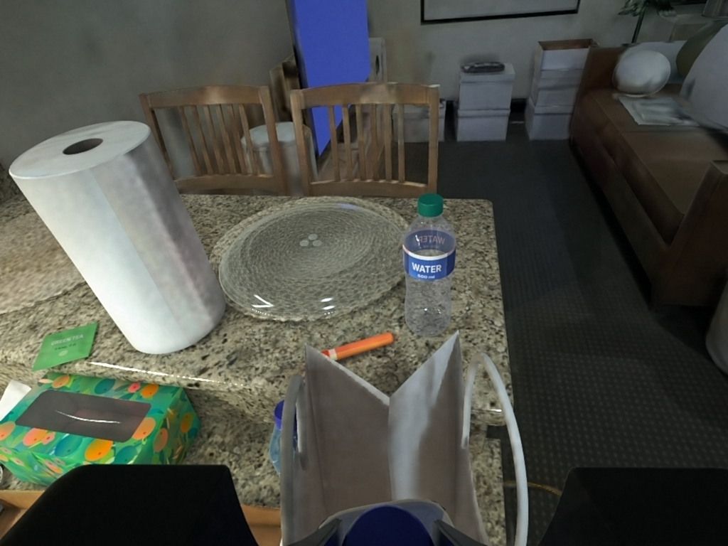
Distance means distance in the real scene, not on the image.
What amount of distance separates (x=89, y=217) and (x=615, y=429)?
5.454 ft

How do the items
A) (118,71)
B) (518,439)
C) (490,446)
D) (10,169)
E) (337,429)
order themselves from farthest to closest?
1. (118,71)
2. (490,446)
3. (10,169)
4. (337,429)
5. (518,439)

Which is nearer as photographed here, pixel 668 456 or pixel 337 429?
pixel 337 429

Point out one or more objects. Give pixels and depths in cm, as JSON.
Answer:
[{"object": "white paper bag", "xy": [374, 437], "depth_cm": 30.9}, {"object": "chair", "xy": [223, 91], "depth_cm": 139.3}, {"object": "round plate", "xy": [341, 274], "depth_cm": 65.0}, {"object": "white paper towel roll", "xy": [163, 264], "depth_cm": 52.0}, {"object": "clear water bottle", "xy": [419, 259], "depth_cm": 48.9}]

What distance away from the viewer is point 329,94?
1.294 meters

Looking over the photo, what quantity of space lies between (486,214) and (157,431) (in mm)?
655

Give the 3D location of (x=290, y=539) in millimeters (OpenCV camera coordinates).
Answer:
(-25, 91, 141)

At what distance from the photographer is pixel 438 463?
0.388m

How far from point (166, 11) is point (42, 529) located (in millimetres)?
2014

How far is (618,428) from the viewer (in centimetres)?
145.6

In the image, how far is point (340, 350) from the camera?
0.551 metres

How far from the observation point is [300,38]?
65.88 inches

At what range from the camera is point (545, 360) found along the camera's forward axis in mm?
1703

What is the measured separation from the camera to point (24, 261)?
2.649ft

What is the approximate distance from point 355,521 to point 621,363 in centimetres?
187.5

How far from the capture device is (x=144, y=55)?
59.31 inches

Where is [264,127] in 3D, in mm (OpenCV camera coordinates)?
(-427, -621, 1774)

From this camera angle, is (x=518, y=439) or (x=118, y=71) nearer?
(x=518, y=439)
